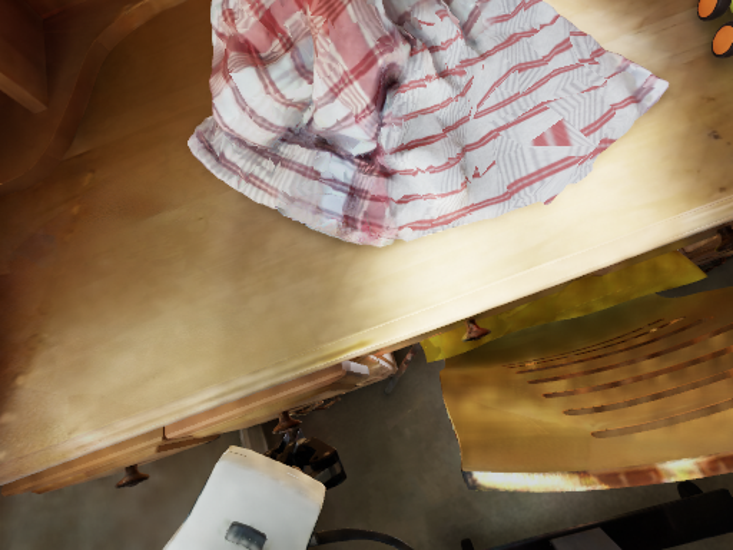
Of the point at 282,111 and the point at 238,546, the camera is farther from the point at 282,111.
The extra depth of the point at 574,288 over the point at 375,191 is 0.20 m.
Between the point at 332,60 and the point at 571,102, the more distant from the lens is the point at 571,102.
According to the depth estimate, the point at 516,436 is 0.28 m from the camera.
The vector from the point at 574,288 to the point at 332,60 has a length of 0.44 m.
